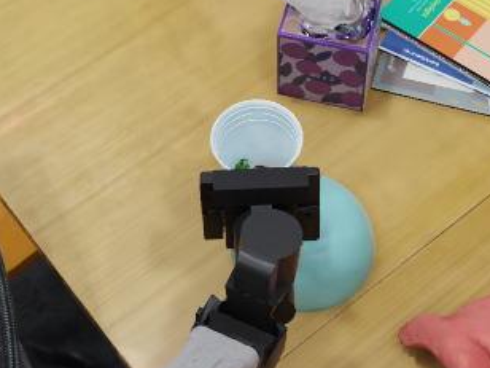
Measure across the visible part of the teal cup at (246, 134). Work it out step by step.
Real size ≈ 9.6 cm
Edge pixels: (210, 134), (302, 134)
Size in the image = 302 - 210 = 92 px
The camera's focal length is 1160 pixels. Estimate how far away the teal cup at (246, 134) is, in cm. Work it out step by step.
Distance from the camera = focal length * real size / size in the image = 1160 * 9.6 / 92 = 121.0 cm
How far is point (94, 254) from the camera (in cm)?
137.0
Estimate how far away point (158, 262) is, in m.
1.361
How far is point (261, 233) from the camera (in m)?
1.056
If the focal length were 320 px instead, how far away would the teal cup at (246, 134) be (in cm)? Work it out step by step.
Distance from the camera = focal length * real size / size in the image = 320 * 9.6 / 92 = 33.4 cm
